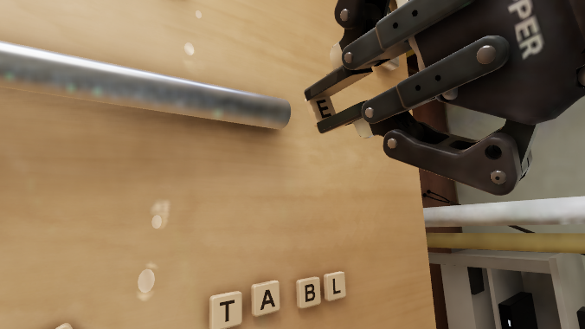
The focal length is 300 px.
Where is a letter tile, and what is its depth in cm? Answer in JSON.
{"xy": [311, 287], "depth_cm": 21.7}
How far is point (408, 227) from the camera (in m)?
0.306
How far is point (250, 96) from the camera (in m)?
0.191
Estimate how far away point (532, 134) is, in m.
0.113
